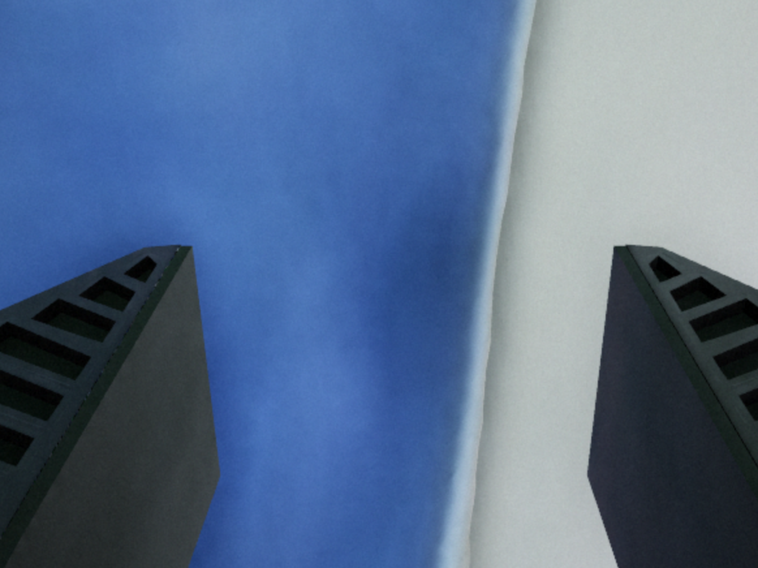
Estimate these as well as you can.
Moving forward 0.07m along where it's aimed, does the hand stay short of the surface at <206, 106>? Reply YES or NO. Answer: NO
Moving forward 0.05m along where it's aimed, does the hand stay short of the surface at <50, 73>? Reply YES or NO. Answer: NO
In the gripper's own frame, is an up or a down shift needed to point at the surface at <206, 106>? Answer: In the gripper frame, pointing straight at the surface at <206, 106> requires the gripper to move up.
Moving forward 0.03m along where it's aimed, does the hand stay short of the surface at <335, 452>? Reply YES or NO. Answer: NO
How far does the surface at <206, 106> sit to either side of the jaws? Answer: 2.5cm to the left, more or less.
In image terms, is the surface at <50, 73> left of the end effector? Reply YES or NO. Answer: YES
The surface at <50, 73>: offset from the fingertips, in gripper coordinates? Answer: It's 4.6cm to the left, 2.2cm up and 3.6cm forward in the gripper's frame.
